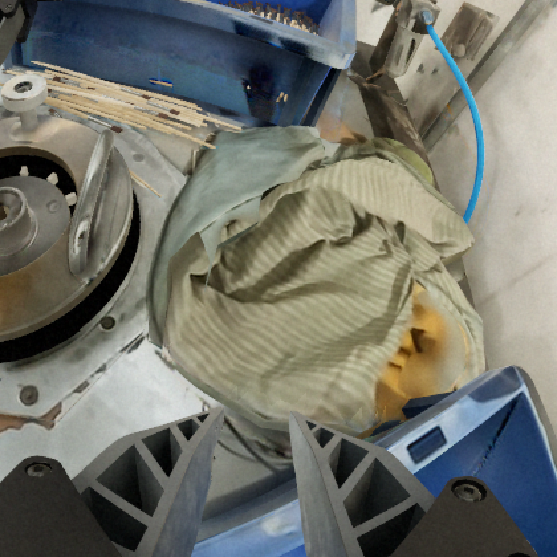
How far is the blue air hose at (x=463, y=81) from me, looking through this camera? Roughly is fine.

The distance from the camera to the blue air hose at (x=463, y=81) is 38 cm.

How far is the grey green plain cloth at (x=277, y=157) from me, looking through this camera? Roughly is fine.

The distance from the camera to the grey green plain cloth at (x=277, y=157) is 37 cm.

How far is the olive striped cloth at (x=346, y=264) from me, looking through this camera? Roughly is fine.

The distance from the camera to the olive striped cloth at (x=346, y=264) is 31 cm.

